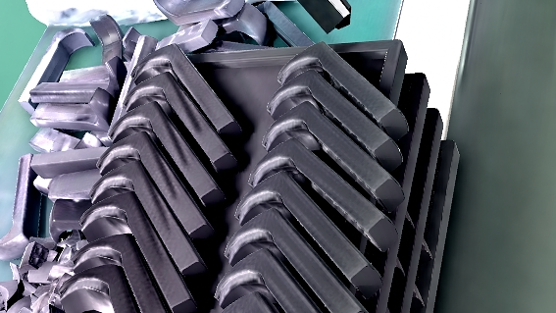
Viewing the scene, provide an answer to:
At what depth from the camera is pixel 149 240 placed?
46.6cm

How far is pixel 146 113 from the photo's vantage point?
0.527 meters

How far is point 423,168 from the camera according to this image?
1.735 feet

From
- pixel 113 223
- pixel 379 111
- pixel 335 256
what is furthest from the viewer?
pixel 113 223

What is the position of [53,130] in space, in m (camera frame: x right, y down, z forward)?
(-0.204, -0.023, 0.746)

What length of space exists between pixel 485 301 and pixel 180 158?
21.0 centimetres

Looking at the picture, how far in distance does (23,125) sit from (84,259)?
14.25 inches

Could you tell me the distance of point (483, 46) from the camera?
2.109 feet

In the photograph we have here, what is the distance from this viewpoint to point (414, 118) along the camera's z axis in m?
0.514

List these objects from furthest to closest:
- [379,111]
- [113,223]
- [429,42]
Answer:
[429,42], [113,223], [379,111]

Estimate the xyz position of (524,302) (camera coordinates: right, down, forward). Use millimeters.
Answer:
(151, 90, 506)

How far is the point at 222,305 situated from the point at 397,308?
109 millimetres

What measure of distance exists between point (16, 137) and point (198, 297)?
1.295 feet

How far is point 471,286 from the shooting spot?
52.5 centimetres

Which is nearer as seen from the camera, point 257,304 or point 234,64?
point 257,304

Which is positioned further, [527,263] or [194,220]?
[527,263]

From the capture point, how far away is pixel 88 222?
1.586 ft

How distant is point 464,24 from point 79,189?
0.334 metres

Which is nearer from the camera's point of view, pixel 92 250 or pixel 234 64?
pixel 92 250

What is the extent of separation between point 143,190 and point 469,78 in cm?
27.7

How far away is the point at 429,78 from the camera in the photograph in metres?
0.637

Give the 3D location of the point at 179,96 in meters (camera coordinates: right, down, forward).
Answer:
(-0.063, -0.038, 0.528)

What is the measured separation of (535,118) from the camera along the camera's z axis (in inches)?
23.02
